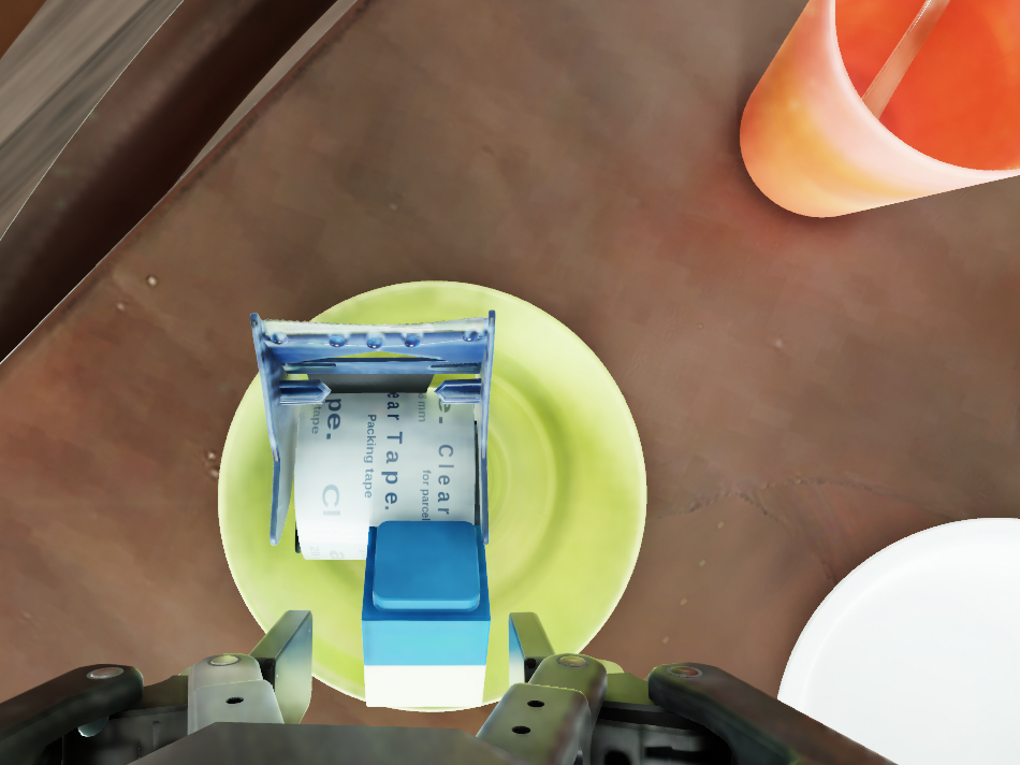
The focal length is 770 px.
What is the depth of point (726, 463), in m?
0.265
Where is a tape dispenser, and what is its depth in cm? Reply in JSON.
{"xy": [388, 444], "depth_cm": 21.2}
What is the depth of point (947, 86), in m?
0.240
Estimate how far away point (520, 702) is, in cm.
10.9
